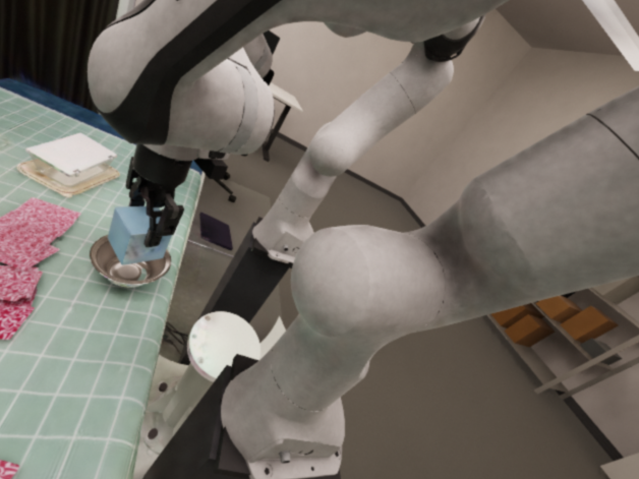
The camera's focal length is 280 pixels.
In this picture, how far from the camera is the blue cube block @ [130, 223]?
42.2 centimeters
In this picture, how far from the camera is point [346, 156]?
62.4 centimeters
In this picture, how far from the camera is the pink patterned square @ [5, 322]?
35.3 centimeters
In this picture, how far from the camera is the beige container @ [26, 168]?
54.9 centimeters
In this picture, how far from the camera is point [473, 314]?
29.9 centimeters
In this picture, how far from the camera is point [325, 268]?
22.7 centimeters
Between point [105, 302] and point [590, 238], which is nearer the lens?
point [590, 238]
